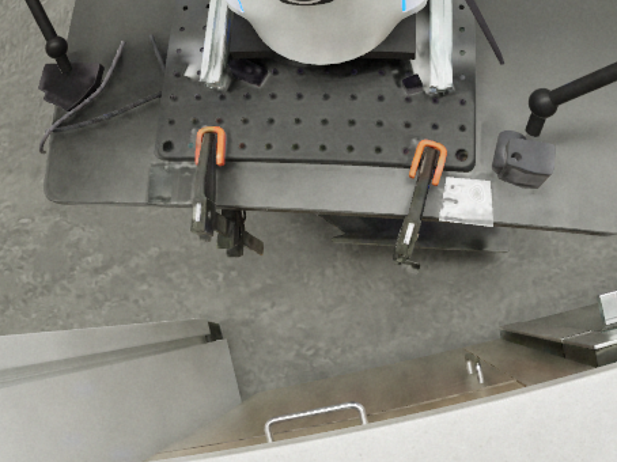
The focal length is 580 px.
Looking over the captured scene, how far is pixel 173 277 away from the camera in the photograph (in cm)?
140.7

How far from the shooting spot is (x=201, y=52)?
56.1 cm

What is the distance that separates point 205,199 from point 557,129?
33.3 centimetres

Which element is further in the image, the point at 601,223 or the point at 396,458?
the point at 601,223

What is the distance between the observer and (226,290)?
4.536 feet

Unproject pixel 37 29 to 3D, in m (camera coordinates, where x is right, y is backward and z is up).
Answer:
(-0.821, -1.578, 0.637)

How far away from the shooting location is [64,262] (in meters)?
1.459

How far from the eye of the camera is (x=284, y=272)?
1.367 m

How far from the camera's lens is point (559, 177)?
50.5 centimetres

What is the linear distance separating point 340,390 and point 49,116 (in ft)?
3.802

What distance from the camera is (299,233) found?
54.10 inches

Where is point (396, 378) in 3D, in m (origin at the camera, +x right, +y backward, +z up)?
(0.145, -0.918, -0.239)

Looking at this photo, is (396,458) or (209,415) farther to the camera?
(209,415)

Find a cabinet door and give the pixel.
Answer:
[412,390]

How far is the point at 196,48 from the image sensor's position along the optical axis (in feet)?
1.841

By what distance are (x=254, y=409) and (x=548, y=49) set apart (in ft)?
2.302

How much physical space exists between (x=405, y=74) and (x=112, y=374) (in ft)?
1.840
